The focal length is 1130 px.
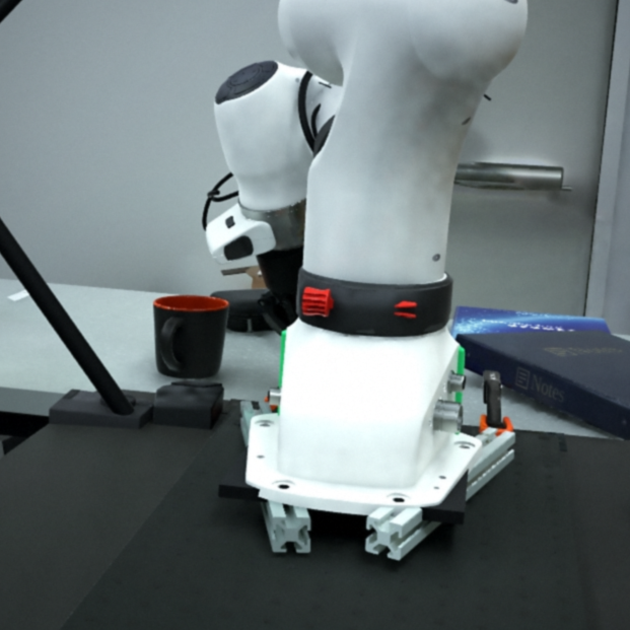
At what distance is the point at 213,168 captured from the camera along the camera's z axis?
3.17 m

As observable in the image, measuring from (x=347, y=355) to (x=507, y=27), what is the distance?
0.25m

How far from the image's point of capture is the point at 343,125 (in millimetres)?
799

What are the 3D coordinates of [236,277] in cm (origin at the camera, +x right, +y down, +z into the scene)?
(-22.3, -10.7, 321.6)

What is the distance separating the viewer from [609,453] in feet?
3.38

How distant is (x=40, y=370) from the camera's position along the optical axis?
4.217 ft

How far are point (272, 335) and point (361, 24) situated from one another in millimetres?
814

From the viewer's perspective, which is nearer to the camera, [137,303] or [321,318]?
[321,318]

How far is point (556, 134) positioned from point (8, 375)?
7.063 ft

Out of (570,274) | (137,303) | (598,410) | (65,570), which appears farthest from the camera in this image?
(570,274)

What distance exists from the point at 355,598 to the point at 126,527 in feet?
0.65

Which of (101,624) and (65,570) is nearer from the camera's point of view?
(101,624)

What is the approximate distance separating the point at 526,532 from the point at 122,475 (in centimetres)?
32.5

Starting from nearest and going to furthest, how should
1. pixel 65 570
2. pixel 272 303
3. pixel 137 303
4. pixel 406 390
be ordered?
pixel 65 570 < pixel 406 390 < pixel 272 303 < pixel 137 303

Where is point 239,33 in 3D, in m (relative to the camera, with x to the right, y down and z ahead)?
(-0.206, -0.771, 3.088)

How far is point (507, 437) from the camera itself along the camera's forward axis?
0.95 meters

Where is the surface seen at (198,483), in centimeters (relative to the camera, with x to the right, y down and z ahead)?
(-9.0, 13.0, 87.2)

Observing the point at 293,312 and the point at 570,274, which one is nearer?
the point at 293,312

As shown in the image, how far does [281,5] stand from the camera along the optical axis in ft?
2.95

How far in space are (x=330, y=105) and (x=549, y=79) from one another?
212.3cm

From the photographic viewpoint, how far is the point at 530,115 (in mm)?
3083

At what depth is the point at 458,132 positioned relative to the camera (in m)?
0.80

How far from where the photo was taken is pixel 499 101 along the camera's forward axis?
3095 mm
